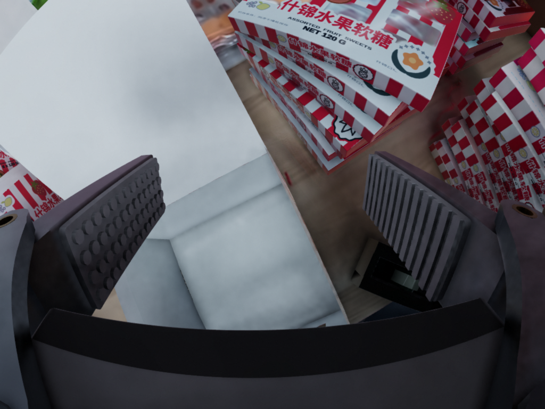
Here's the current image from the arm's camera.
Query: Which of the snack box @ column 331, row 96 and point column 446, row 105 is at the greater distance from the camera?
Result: It would be point column 446, row 105.
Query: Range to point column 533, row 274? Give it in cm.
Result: About 1.9 centimeters.
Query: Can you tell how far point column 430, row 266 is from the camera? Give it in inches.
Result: I'd say 2.1 inches.
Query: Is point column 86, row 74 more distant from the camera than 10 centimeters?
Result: yes
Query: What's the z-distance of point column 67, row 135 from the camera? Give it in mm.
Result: 173 millimeters from the camera.
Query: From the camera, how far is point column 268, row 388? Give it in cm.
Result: It's about 1.7 centimeters away.
